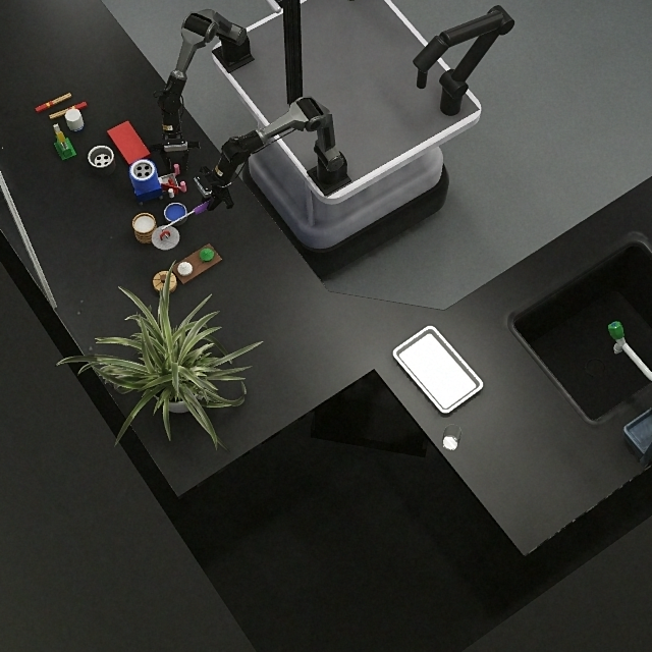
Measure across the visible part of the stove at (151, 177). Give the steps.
Physical size ≈ 13.1 cm
Edge pixels: (145, 158), (158, 196)
Apparent size = sqrt((158 - 145)^2 + (196 - 158)^2) = 40 px
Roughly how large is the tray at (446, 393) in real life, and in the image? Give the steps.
Physical size ≈ 25.8 cm
Edge pixels: (411, 338), (464, 400)
Apparent size = sqrt((464 - 411)^2 + (400 - 338)^2) = 82 px
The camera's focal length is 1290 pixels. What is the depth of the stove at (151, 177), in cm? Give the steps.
Distance from the camera = focal length * physical size / apparent size = 1290 * 13.1 / 40 = 422.5 cm
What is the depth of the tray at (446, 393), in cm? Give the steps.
Distance from the camera = focal length * physical size / apparent size = 1290 * 25.8 / 82 = 405.9 cm
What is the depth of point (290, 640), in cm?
438.6
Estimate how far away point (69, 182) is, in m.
4.261
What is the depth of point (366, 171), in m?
4.281
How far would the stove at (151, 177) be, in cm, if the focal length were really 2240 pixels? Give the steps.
Distance from the camera = focal length * physical size / apparent size = 2240 * 13.1 / 40 = 733.6 cm
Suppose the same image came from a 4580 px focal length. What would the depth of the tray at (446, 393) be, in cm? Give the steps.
Distance from the camera = focal length * physical size / apparent size = 4580 * 25.8 / 82 = 1441.0 cm
